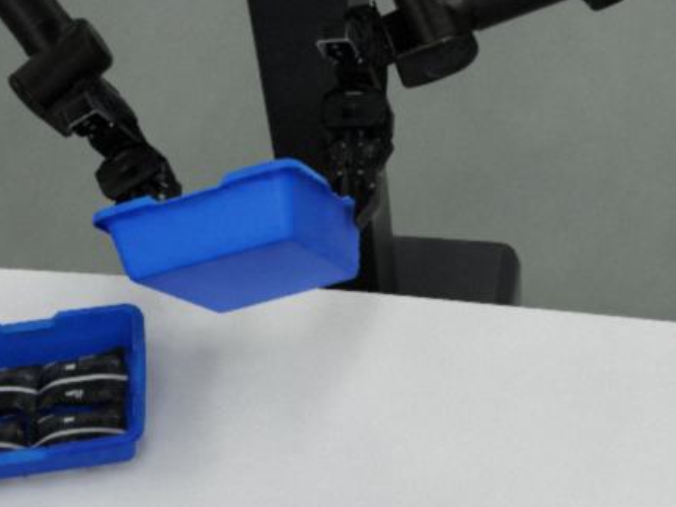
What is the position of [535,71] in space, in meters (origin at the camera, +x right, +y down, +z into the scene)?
(0.491, -0.449, 3.608)

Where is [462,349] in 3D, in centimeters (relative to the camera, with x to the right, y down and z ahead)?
(16.9, 13.1, 196.3)

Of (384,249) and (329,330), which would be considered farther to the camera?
(384,249)

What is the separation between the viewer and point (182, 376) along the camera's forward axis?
1980 millimetres

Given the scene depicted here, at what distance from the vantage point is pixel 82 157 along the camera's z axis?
139.14 inches

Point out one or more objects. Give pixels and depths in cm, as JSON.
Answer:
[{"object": "blue bin", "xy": [263, 244], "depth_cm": 153.2}]

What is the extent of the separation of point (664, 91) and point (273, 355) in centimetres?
183.2

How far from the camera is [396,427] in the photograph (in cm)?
187.8

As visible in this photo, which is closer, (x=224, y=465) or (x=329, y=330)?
(x=224, y=465)

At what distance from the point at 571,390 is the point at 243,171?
61.0 centimetres

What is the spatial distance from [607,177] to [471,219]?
0.337 meters

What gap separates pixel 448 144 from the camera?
3442 millimetres

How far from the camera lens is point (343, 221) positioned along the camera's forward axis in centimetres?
170.6

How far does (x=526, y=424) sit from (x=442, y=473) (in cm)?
13.3

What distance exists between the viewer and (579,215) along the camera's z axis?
10.599 feet

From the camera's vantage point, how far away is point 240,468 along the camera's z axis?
185.7 centimetres

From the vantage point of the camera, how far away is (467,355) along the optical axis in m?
1.954
